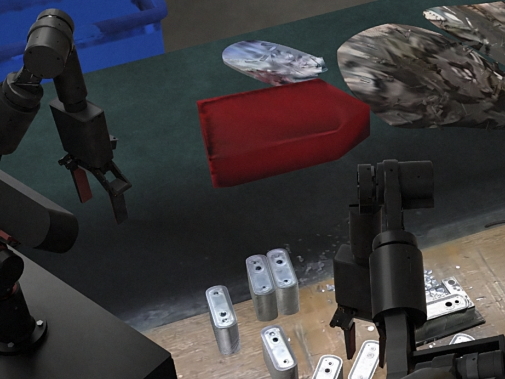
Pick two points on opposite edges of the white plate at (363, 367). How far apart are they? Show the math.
Real span ≈ 3.7 cm
Edge pixels: (356, 358), (376, 367)
Span in pixels = √((376 - 356)² + (367 - 358)²) = 22 px
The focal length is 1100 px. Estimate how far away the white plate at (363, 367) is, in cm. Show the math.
Depth = focal length × real span / span in pixels = 1100 × 3.7 / 22 = 185.0 cm
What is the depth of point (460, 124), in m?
2.239
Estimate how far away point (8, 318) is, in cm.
113.3
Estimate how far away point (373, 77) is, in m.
2.335
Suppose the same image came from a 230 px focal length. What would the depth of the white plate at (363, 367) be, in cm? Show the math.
Depth = focal length × real span / span in pixels = 230 × 3.7 / 22 = 38.7 cm
